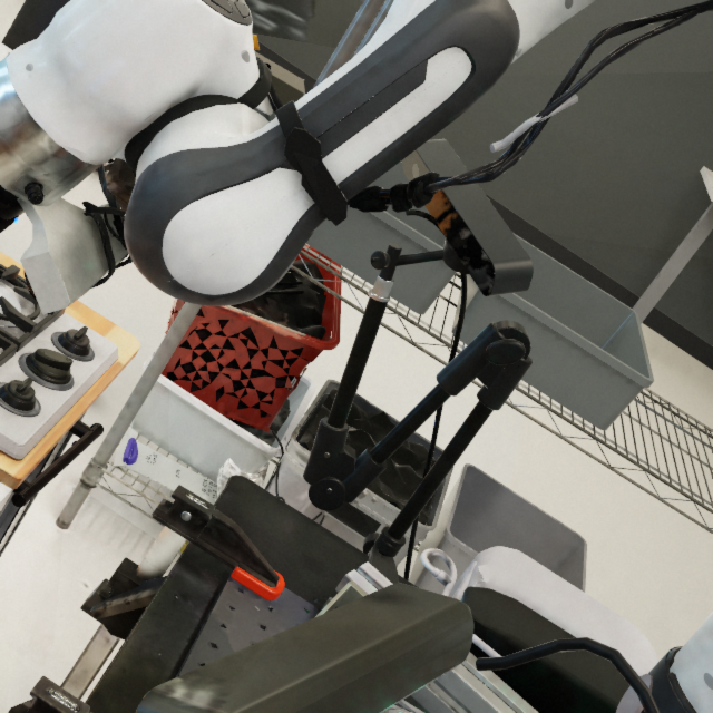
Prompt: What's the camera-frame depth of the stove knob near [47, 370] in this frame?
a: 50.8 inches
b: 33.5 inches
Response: a

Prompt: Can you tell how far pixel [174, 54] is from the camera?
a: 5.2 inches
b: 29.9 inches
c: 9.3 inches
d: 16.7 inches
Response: b

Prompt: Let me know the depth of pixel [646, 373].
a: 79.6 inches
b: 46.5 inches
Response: a

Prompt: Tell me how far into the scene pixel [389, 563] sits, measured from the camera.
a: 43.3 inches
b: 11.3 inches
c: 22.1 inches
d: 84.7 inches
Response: a

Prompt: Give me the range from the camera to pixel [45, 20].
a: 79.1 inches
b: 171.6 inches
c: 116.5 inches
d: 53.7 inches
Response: d

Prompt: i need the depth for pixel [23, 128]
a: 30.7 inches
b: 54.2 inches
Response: a

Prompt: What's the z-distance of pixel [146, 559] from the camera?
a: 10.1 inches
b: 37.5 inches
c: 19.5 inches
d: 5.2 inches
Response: b

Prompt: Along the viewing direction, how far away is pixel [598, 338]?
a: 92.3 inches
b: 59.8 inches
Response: a

